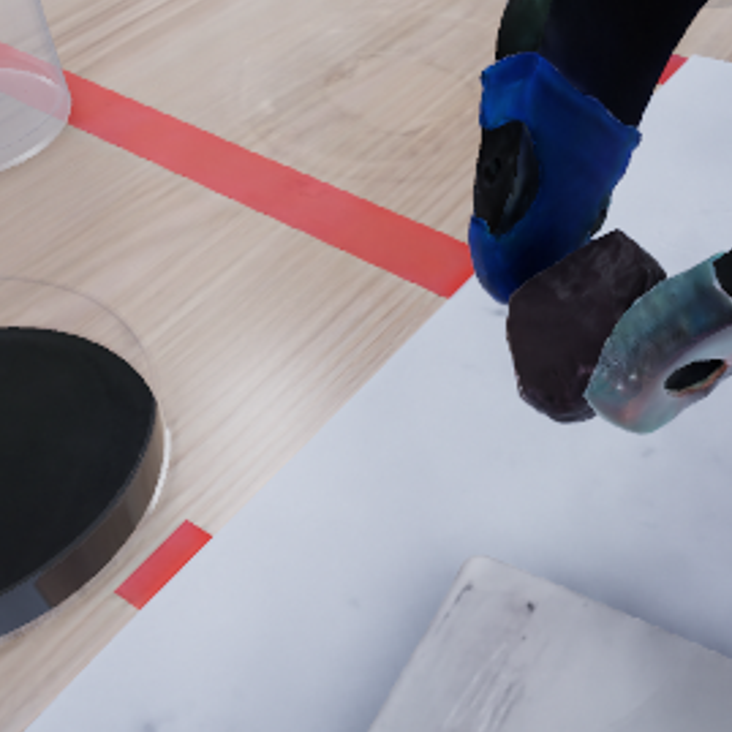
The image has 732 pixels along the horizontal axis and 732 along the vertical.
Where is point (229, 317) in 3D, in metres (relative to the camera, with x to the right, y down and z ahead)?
(-0.032, -0.010, 0.204)

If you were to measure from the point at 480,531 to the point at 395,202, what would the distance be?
107mm

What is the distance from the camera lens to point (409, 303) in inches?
8.04

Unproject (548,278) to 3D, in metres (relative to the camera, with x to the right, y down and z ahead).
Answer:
(0.027, -0.012, 0.124)

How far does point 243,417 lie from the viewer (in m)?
0.181

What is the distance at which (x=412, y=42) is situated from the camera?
0.960 feet

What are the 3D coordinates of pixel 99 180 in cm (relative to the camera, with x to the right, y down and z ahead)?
(-7.2, -4.8, 24.6)

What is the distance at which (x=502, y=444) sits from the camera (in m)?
0.171

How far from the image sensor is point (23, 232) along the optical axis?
0.231 m

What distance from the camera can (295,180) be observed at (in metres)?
0.241

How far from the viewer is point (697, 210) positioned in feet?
0.731

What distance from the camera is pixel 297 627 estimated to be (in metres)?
0.144

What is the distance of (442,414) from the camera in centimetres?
17.8
